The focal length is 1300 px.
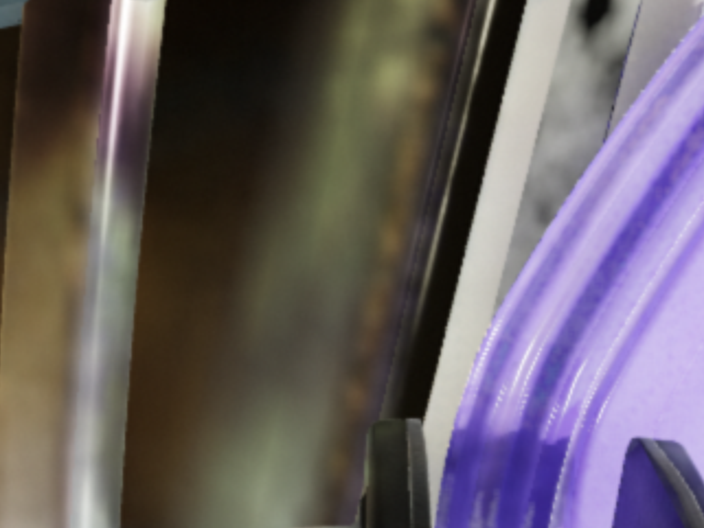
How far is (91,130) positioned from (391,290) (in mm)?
60

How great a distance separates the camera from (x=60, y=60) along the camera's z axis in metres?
0.24

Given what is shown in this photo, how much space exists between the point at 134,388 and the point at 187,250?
0.04 metres

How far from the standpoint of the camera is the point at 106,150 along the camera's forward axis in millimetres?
230

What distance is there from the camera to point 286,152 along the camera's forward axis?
25.3cm

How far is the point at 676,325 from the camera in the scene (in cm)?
18.5

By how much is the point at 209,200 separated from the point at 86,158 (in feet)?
0.14

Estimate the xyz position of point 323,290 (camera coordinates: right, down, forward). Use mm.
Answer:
(-5, 5, 243)

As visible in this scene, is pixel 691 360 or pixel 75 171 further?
pixel 75 171

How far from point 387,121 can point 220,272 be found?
0.05 m

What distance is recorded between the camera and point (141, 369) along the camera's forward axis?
0.28 metres

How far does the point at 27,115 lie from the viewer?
247 mm

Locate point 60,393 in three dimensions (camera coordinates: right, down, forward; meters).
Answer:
(-0.055, 0.024, 0.241)

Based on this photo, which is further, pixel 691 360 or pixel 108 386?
pixel 108 386

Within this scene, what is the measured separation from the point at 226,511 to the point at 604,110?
0.12 m

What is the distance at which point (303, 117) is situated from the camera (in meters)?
0.25

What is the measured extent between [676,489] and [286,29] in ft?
0.45

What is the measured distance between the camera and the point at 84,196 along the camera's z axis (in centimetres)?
23.2

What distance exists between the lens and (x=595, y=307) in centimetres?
16.3

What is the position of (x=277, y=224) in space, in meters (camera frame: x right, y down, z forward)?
(-0.015, -0.008, 0.254)
